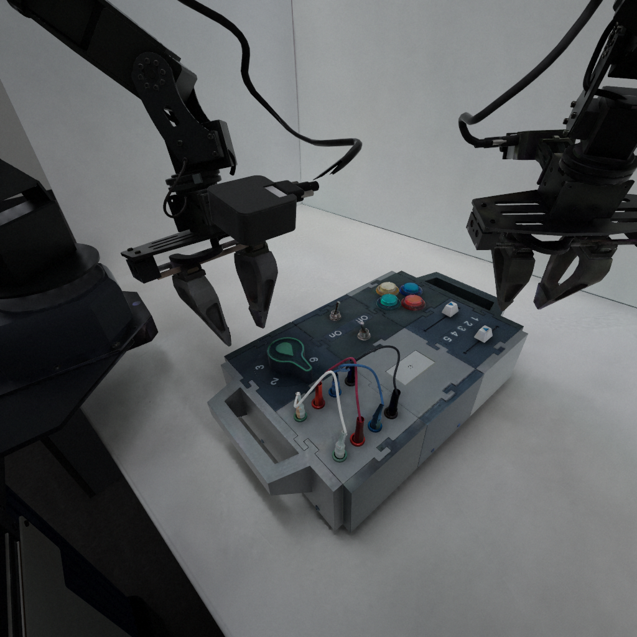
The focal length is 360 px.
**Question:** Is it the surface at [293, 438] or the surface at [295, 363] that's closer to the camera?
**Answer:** surface at [293, 438]

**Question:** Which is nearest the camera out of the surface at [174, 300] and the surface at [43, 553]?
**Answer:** surface at [43, 553]

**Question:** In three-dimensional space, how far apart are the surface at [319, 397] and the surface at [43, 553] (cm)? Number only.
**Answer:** 41.6

